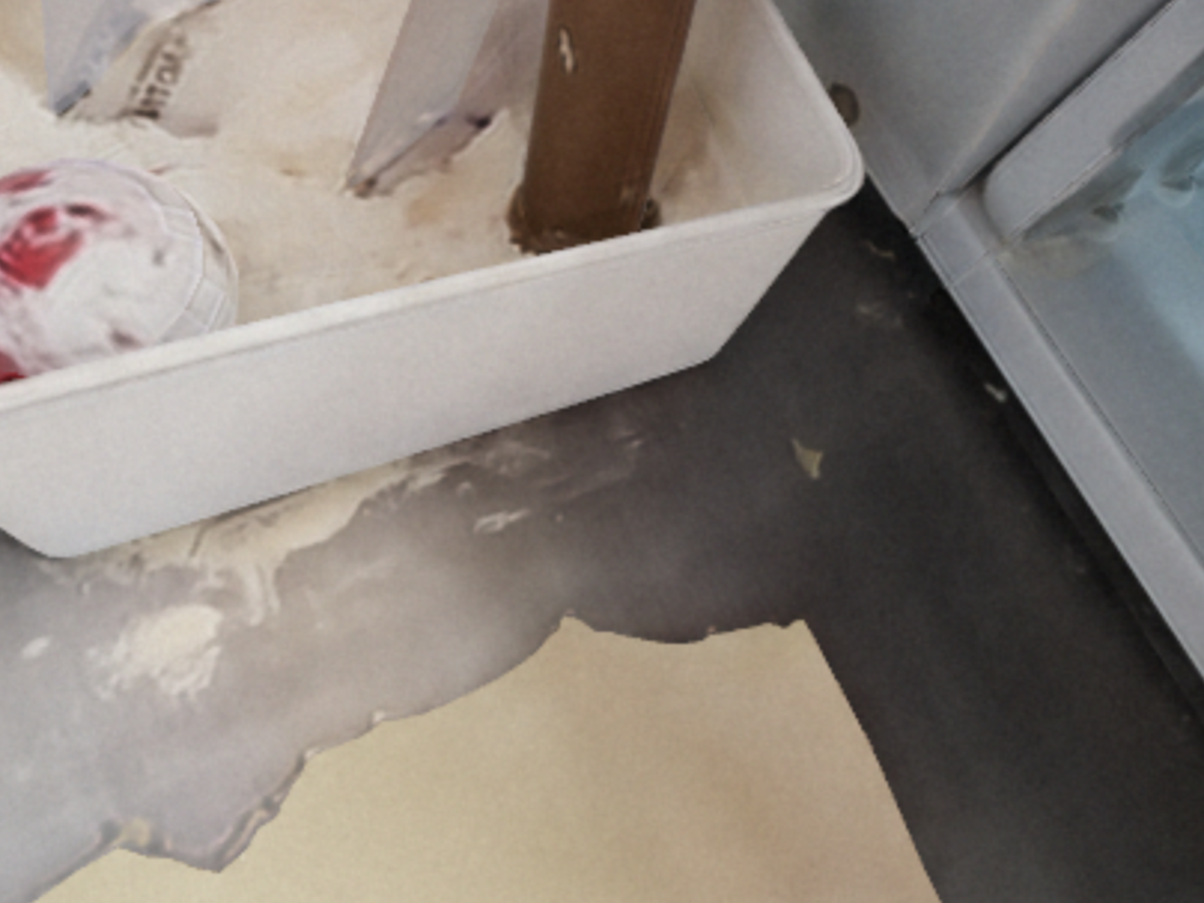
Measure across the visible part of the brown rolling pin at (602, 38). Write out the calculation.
Physical size ~ 2.9 cm
Edge pixels: (545, 30), (685, 50)
Apparent size = sqrt((685 - 545)**2 + (50 - 30)**2) = 141 px
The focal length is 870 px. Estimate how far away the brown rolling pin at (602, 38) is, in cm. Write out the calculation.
Distance from the camera = focal length * physical size / apparent size = 870 * 2.9 / 141 = 17.9 cm
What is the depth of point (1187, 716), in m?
0.249
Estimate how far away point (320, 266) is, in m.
0.189
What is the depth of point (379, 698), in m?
0.199
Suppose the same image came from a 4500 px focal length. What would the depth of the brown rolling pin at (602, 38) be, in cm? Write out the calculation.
Distance from the camera = focal length * physical size / apparent size = 4500 * 2.9 / 141 = 92.6 cm
